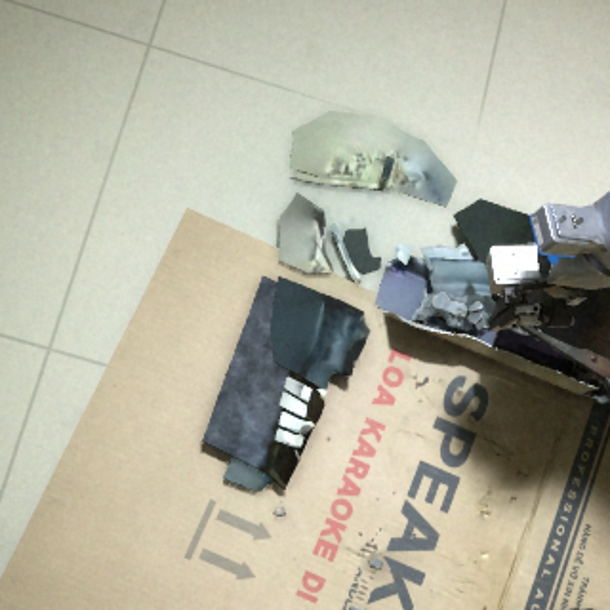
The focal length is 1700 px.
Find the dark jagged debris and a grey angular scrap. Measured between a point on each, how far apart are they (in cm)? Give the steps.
Dark jagged debris: at (328, 334), depth ≈ 181.2 cm
Grey angular scrap: at (311, 256), depth ≈ 186.3 cm
Gap in the image plane ≈ 8.7 cm
Depth gap = 186.3 − 181.2 = 5.1 cm
Total distance = √(gap in the image plane² + depth gap²) = √(8.7² + 5.1²) = 10.1 cm
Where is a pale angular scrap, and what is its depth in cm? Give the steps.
Position in the image: (359, 161)
Edge pixels: (291, 133), (449, 170)
Span in the image = √((449 − 291)² + (170 − 133)²) = 162 px
True span ≈ 18.7 cm
Depth = focal length × true span / span in the image = 1700 × 18.7 / 162 = 196.2 cm
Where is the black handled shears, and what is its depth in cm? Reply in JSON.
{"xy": [607, 374], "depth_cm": 185.5}
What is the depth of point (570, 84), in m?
2.067
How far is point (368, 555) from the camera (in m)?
1.750
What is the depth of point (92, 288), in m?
1.796
